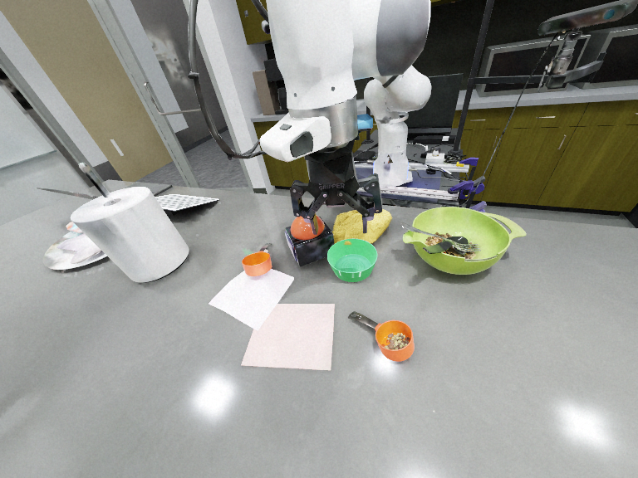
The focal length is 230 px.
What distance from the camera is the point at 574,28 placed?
58.9 cm

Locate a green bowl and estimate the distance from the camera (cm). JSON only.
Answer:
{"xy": [492, 239], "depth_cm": 52.3}

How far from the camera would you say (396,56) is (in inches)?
11.10

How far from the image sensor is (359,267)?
1.870 ft

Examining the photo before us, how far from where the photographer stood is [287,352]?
431 mm

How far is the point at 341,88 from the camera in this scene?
25.3cm

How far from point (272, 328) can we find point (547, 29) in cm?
106.7

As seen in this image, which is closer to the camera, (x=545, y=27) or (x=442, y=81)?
(x=545, y=27)

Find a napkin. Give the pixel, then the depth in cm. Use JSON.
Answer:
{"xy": [284, 347], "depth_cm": 44.0}

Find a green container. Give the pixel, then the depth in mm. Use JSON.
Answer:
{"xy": [342, 259], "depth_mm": 602}

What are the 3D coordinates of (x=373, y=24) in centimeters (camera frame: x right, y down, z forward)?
(6.3, -24.9, 26.5)

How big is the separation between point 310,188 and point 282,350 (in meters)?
0.307

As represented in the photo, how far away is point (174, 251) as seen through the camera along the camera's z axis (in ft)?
2.120

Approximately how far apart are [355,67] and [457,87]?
1.265 metres

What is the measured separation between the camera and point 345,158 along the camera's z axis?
314mm

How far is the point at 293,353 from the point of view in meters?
0.428

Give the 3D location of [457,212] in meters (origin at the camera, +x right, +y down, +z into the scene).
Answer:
(0.347, -0.068, 0.572)

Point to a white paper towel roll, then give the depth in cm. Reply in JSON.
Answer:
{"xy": [117, 235], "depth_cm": 53.6}

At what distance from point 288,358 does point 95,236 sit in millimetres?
526

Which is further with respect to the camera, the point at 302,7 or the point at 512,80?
the point at 512,80

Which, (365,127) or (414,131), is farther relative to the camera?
(414,131)
